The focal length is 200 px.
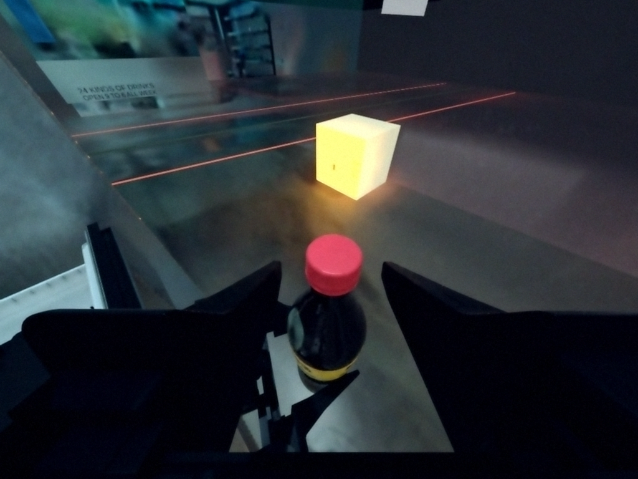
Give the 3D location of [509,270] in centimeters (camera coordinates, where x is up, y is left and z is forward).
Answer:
(-23.1, -139.9, 143.8)

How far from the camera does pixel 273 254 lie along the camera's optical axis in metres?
1.548

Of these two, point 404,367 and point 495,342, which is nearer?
point 495,342

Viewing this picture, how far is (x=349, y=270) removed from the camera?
0.305 ft

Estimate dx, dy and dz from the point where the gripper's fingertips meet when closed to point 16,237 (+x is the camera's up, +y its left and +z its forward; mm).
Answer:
(21, 796, 397)

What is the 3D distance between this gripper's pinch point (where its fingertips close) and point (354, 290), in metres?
1.276

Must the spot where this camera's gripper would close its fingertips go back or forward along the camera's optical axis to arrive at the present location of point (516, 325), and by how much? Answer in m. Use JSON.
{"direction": "back", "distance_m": 0.069}

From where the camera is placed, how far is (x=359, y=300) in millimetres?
1273

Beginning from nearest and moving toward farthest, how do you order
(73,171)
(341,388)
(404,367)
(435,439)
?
1. (341,388)
2. (73,171)
3. (435,439)
4. (404,367)

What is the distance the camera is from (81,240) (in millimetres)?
602

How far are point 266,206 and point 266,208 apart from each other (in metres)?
0.032

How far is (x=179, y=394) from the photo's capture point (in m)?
0.044

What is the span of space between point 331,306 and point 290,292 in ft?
4.109

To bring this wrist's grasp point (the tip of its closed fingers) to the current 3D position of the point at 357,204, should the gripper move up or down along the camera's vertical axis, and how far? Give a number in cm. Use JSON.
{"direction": "up", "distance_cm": 37.4}

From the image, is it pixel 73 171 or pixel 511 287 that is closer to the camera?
pixel 73 171

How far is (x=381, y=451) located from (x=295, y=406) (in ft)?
3.382

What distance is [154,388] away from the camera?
3.8 cm

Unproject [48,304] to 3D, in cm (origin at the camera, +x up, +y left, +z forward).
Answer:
(-17.5, 73.4, 53.1)

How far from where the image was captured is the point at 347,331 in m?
0.130

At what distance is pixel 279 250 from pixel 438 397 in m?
1.551

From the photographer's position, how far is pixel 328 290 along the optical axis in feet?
0.329

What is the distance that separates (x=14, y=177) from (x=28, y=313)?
346 mm

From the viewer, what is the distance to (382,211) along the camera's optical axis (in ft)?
6.375

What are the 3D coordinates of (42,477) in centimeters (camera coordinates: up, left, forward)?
(-3.8, 4.4, 3.1)

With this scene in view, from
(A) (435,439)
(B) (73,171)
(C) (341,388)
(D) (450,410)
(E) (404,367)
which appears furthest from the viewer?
(E) (404,367)

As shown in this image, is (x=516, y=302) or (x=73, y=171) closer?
(x=73, y=171)
